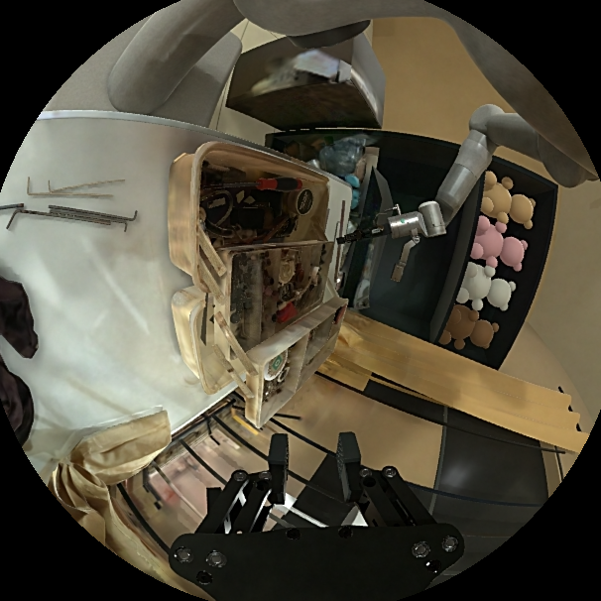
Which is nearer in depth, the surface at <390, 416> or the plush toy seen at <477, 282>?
surface at <390, 416>
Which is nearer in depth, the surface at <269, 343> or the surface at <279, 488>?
surface at <279, 488>
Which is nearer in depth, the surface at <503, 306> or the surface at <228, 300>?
surface at <228, 300>
